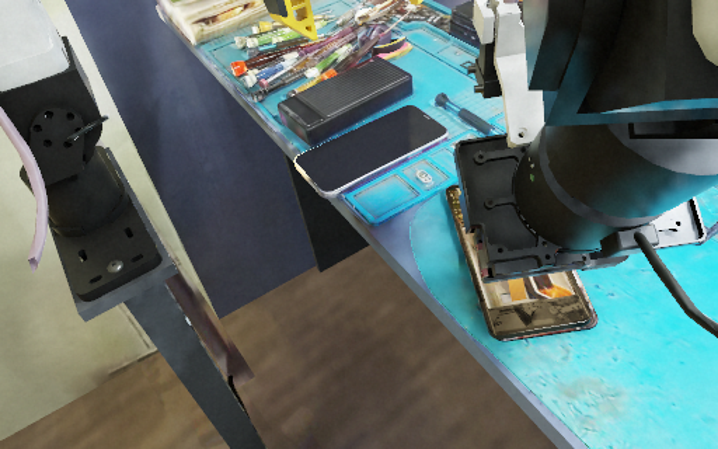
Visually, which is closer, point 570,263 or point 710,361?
point 570,263

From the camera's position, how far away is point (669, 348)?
0.358m

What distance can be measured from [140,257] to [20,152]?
0.125 meters

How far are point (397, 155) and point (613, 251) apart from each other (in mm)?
316

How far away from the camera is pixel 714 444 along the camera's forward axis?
0.314 m

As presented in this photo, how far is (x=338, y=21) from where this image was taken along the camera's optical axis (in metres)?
0.735

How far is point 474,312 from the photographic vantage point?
398 millimetres

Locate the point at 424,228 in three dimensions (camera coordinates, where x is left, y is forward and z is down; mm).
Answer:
(-54, 462, 3)

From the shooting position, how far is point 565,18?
105 mm

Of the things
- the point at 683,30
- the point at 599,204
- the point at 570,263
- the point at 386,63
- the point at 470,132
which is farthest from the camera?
the point at 386,63

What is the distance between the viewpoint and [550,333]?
1.226ft

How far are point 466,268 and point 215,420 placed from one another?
1.599 ft

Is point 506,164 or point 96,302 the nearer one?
point 506,164

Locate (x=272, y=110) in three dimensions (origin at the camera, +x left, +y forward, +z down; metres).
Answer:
(0.096, 0.619, -0.127)

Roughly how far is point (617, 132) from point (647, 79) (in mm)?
68

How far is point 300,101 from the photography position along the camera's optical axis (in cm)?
57.4

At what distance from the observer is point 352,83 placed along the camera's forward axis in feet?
1.920

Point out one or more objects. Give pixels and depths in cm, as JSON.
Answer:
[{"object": "black smartphone", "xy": [319, 169], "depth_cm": 52.0}, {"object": "black power bank", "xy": [316, 126], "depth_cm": 54.3}]
